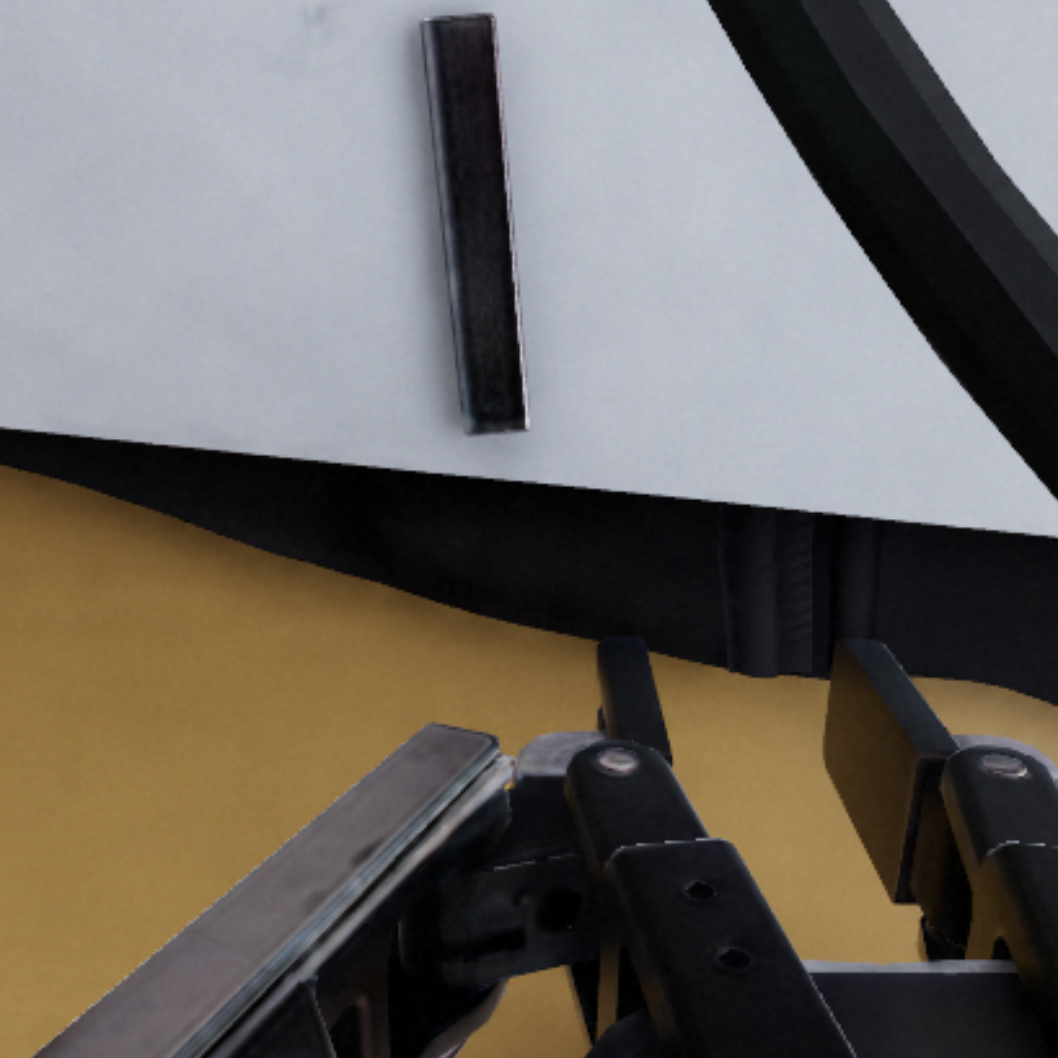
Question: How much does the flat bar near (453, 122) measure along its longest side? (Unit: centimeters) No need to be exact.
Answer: About 6 centimeters.

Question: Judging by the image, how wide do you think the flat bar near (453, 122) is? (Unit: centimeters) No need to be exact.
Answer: About 1 centimeter.

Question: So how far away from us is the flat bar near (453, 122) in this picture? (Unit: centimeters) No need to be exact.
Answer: About 16 centimeters.

